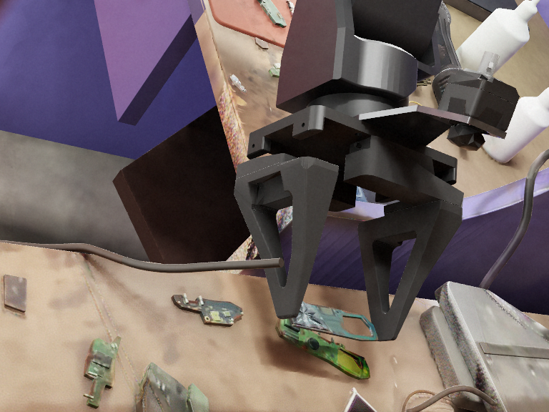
- camera range to pixel (290, 141): 469 mm
- depth reading for pixel (500, 214): 589 mm
- lens-to-pixel (184, 398) distance: 407 mm
- pixel (184, 398)–pixel (215, 287) distance: 83 mm
- camera-to-pixel (215, 287) distance: 475 mm
- farther item, pixel (289, 85) vs pixel (352, 277): pixel (352, 277)
- pixel (413, 363) depth estimate: 540 mm
- pixel (352, 277) to pixel (413, 363) straight line: 88 mm
